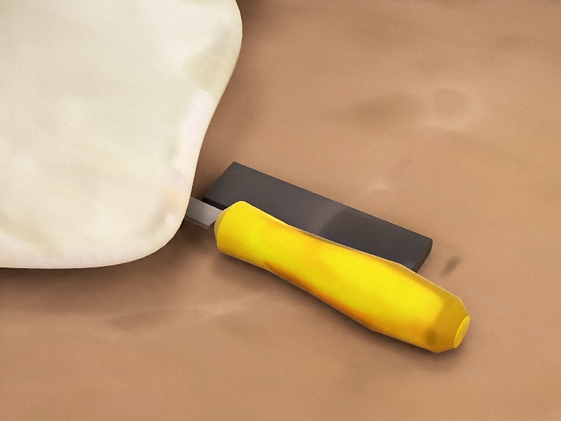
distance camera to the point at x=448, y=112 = 32 inches
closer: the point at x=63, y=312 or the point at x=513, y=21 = The point at x=63, y=312
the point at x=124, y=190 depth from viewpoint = 26 inches
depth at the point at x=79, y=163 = 26 inches
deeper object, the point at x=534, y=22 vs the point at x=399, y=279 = The point at x=534, y=22
